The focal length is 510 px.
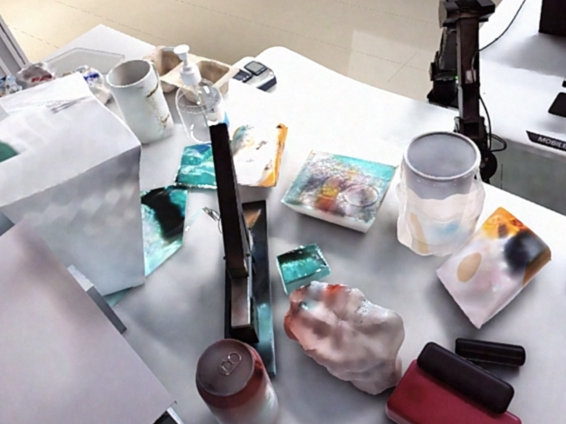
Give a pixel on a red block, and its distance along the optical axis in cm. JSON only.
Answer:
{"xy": [433, 396], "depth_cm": 50.9}

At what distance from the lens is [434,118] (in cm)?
129.0

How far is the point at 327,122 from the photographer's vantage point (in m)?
0.85

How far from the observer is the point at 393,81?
266.3 centimetres

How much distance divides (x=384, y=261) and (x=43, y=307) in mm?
417

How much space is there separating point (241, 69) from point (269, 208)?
2.773ft

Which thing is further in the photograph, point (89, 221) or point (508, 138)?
point (508, 138)

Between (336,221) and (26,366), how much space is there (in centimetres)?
43.6

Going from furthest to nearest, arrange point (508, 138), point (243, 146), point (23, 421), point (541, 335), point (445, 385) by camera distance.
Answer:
point (508, 138) > point (243, 146) > point (541, 335) > point (445, 385) > point (23, 421)

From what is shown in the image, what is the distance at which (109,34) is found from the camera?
117.7 cm

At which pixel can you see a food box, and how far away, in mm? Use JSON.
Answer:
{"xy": [346, 196], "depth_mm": 689}

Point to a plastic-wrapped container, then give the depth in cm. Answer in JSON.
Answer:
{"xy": [442, 188], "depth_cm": 57.5}

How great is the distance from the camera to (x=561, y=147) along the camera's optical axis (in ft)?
3.96

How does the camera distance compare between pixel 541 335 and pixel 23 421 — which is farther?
pixel 541 335

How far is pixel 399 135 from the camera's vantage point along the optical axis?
50.00 inches

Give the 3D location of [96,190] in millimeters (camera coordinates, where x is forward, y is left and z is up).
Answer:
(593, 220, 25)

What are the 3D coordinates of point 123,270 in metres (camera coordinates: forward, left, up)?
(0.662, 0.210, -0.077)

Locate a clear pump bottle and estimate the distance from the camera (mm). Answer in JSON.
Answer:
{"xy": [209, 107], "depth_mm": 809}

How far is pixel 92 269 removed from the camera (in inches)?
25.46

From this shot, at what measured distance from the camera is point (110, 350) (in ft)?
1.15

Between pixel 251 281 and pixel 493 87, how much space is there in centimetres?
104.5
